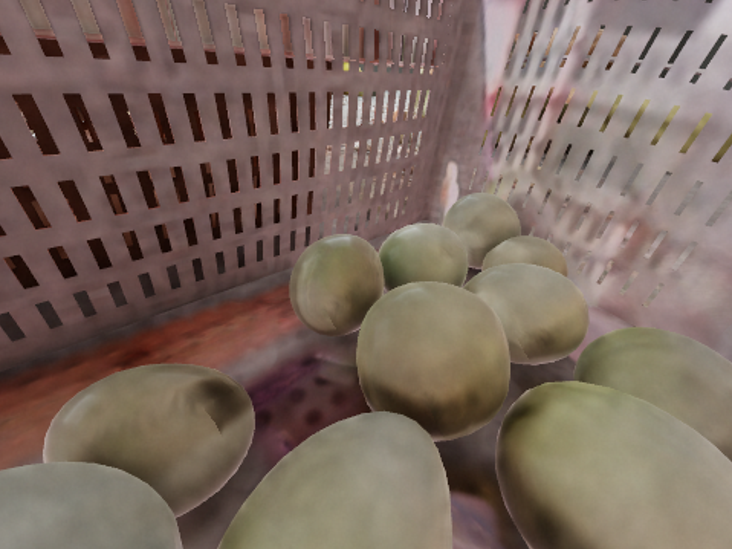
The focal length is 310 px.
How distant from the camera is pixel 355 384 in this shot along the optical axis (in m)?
0.202

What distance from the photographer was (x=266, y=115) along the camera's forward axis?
0.709 ft

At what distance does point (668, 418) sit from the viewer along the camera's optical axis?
0.391 ft

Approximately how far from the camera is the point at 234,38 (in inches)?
7.29

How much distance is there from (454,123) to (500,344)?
0.958 feet

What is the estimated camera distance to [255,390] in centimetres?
19.5

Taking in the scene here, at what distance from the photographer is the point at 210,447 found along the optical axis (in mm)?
122

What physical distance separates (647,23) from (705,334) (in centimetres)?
24.1

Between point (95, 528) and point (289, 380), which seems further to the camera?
point (289, 380)

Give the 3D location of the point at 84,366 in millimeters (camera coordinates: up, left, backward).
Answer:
(-58, 179, -204)

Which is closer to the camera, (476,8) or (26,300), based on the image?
(26,300)

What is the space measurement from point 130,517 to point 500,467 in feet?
0.434

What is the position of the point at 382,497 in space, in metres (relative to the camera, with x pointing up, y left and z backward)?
(-0.066, -0.006, -0.092)

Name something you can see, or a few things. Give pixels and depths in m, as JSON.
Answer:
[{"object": "round green produce", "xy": [324, 279], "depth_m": 0.194}]

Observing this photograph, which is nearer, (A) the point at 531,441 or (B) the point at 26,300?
(A) the point at 531,441

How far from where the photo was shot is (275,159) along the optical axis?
12.57 inches

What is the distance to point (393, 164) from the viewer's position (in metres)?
0.329

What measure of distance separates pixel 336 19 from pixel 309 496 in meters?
0.277
